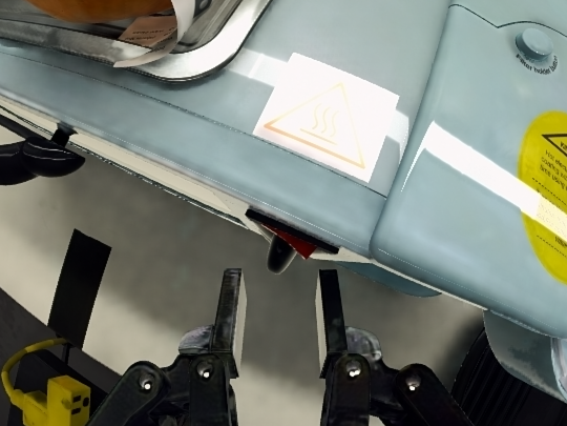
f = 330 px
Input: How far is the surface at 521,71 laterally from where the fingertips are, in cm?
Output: 8.8 cm to the right
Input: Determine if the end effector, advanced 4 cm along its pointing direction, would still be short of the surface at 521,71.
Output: no
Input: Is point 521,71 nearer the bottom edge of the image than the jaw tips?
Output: no
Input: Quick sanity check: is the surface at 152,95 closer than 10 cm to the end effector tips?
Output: yes
